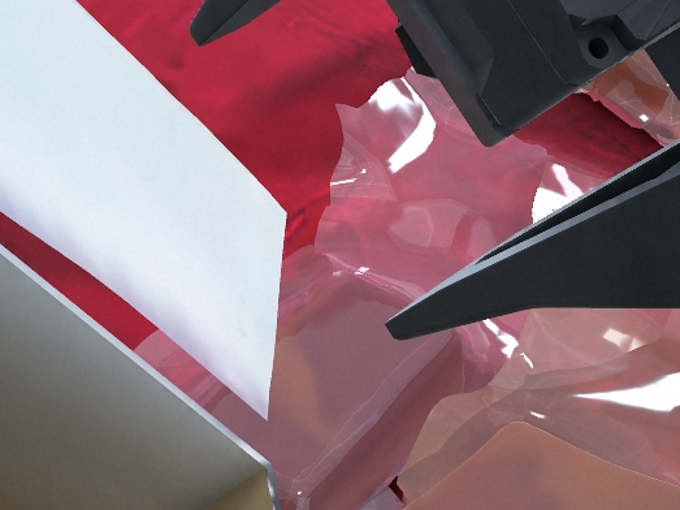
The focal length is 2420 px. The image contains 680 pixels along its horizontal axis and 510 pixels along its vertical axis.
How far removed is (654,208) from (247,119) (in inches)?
18.35

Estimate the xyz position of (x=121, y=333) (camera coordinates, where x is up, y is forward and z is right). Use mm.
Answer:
(-22, 679, -61)

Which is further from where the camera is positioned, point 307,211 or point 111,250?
point 307,211

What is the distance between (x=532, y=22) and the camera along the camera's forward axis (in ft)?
0.723

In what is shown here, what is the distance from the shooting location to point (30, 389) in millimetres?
405

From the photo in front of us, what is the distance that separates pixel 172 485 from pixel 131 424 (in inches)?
0.67

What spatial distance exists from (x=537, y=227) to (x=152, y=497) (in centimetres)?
10.5

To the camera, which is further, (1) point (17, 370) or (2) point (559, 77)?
(1) point (17, 370)

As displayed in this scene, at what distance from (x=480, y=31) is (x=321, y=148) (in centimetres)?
52.3

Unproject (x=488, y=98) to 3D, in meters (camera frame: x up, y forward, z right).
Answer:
(0.015, 0.231, 0.014)

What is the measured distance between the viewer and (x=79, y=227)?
0.393 metres

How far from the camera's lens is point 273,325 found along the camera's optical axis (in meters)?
0.431

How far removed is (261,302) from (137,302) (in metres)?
0.038

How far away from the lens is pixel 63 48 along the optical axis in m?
0.407

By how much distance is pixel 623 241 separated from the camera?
0.310 metres

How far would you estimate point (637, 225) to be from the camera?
307 mm

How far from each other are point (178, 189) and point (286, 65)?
36.7 centimetres

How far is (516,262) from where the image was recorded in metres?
0.328

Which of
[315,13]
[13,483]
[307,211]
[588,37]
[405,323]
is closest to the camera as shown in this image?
[588,37]

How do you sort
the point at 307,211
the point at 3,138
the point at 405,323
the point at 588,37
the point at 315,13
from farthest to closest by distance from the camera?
the point at 315,13
the point at 307,211
the point at 3,138
the point at 405,323
the point at 588,37

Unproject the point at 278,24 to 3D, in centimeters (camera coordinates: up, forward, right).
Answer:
(7.7, 80.2, -2.0)

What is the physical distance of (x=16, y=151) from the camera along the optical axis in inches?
15.22
